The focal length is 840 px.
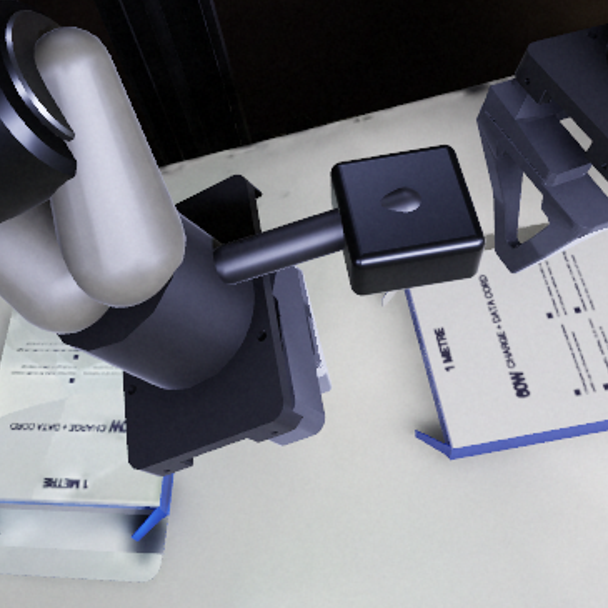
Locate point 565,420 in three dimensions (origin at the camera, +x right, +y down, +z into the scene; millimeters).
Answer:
(121, 54, 405)

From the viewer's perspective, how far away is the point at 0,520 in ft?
1.417

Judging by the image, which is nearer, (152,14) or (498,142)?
(498,142)

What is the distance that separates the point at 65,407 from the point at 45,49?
251mm

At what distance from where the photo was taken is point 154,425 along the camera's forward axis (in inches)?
11.79

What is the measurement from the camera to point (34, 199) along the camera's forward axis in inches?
9.44

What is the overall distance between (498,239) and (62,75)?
8.71 inches

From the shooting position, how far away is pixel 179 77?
827 mm

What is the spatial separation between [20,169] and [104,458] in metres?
0.229

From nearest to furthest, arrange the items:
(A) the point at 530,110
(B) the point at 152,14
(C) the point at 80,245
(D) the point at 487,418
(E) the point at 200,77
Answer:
(C) the point at 80,245 < (A) the point at 530,110 < (D) the point at 487,418 < (B) the point at 152,14 < (E) the point at 200,77

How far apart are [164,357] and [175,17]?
584 millimetres

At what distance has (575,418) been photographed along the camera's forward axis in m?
0.405

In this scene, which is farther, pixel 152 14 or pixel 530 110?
pixel 152 14

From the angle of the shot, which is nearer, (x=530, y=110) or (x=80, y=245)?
(x=80, y=245)

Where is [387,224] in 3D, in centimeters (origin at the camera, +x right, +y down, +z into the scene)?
(2.6, -2.5, 26.5)

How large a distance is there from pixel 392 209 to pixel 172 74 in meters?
0.610

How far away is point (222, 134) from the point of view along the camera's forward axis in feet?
3.085

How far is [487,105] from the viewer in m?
0.331

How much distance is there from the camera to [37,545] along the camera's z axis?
1.390 ft

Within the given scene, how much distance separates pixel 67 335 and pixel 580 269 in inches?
10.81

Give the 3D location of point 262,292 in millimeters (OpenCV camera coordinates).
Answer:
(-15, -4, 297)

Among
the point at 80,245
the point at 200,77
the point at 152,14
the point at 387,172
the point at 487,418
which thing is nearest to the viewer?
the point at 80,245

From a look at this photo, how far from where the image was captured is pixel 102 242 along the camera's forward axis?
242mm
